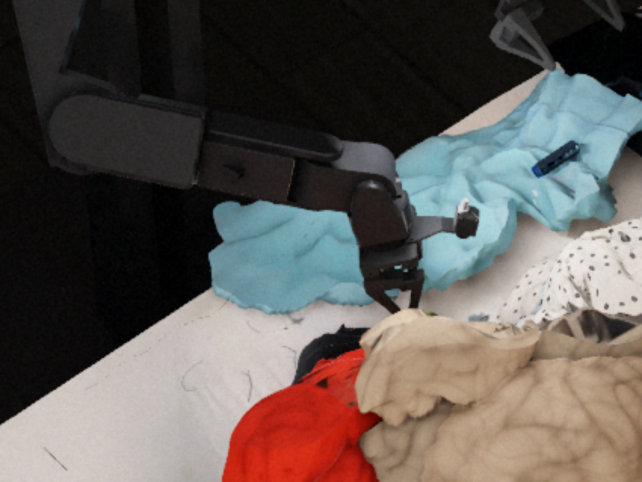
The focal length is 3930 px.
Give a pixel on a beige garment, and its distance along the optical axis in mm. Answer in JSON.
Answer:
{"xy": [595, 449], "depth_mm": 4185}

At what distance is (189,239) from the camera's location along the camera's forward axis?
200.19 inches

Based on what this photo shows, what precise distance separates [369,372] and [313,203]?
0.21 metres

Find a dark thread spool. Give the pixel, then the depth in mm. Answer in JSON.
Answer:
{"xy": [565, 151], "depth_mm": 4575}

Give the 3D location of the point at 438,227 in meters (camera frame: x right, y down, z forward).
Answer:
(0.131, -0.015, 4.356)

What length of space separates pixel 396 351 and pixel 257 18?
177.0cm

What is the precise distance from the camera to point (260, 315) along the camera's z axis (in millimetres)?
4520

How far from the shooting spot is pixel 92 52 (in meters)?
4.79

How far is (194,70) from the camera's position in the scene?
16.036 feet

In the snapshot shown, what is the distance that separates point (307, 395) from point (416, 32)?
1719 mm

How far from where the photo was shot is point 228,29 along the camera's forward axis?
232.85 inches

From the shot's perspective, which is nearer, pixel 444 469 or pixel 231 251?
pixel 444 469

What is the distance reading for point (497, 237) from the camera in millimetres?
4494

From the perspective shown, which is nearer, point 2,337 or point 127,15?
point 127,15

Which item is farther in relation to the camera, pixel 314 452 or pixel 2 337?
pixel 2 337

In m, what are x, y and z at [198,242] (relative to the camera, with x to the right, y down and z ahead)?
(-0.159, 0.002, 5.101)

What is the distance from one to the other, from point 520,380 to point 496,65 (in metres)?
1.67

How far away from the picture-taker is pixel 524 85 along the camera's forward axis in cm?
476.5

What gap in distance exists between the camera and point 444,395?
4.21m
